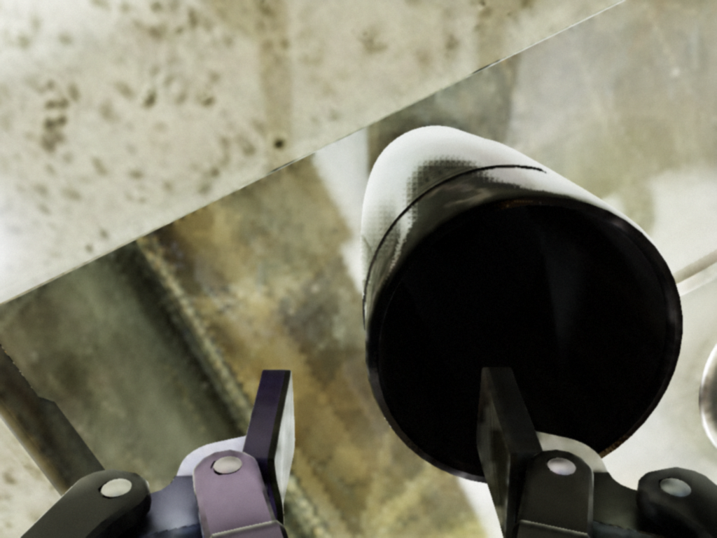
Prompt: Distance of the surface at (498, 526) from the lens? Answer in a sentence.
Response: From the lens, the surface at (498, 526) is about 42.7 cm away.

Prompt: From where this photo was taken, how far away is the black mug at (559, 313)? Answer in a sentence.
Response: The depth at the black mug at (559, 313) is 26.9 cm.

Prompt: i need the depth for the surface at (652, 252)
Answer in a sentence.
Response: From the viewpoint of this photo, the surface at (652, 252) is 19.4 cm away.

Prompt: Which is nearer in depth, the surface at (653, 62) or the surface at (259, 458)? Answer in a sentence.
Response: Out of the surface at (653, 62) and the surface at (259, 458), closest to the camera is the surface at (259, 458).

